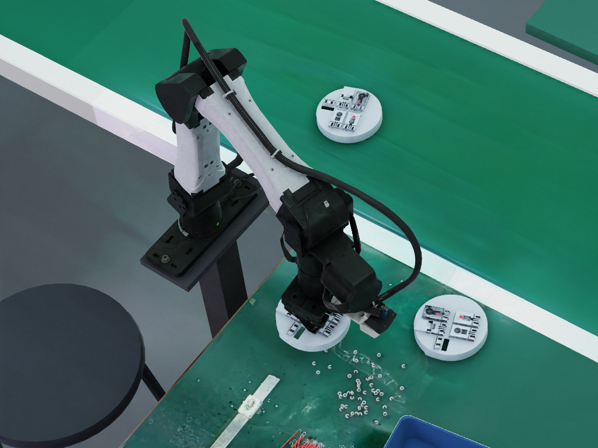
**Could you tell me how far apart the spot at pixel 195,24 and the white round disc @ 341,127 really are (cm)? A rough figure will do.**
36 cm.

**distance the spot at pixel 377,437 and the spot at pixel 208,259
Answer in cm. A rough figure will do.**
40 cm.

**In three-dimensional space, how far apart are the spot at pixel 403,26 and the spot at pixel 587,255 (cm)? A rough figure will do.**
56 cm.

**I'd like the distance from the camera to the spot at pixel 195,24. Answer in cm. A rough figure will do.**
279 cm.

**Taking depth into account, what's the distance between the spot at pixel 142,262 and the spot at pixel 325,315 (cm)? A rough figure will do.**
38 cm.

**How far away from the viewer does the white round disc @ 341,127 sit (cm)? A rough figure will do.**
259 cm.

